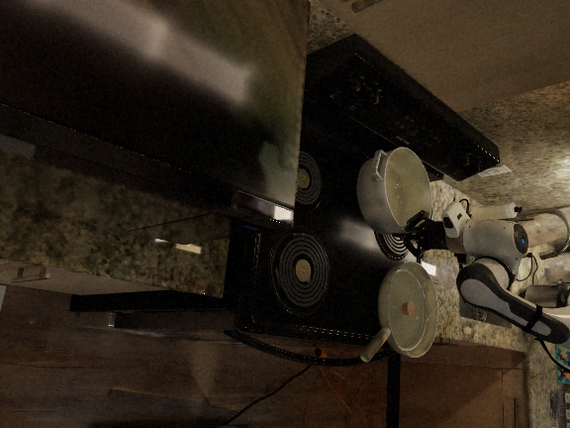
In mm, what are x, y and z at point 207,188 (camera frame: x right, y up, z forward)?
(-117, 38, 810)

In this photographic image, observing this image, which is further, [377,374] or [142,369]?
[377,374]

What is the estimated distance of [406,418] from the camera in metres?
2.89

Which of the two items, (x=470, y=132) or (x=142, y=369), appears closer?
(x=470, y=132)

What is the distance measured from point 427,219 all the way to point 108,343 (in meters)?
1.22

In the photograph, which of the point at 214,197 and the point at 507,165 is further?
the point at 507,165

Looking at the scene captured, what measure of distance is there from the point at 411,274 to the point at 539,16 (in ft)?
3.62

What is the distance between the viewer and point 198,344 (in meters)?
2.18

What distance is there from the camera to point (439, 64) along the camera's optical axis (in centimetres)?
78.1

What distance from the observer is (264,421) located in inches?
93.45

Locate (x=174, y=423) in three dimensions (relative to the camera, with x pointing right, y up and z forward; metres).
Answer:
(-0.422, -0.803, 2.056)

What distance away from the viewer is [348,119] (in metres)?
1.43

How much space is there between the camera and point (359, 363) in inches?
61.87

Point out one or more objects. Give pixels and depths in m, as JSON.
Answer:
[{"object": "round cooking pan", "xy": [431, 330], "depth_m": 1.669}, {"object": "white pot", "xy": [382, 206], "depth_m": 1.389}]

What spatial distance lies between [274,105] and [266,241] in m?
0.42

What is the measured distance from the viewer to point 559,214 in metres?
2.10

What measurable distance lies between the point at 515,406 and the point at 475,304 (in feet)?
5.22

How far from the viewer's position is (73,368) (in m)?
1.81
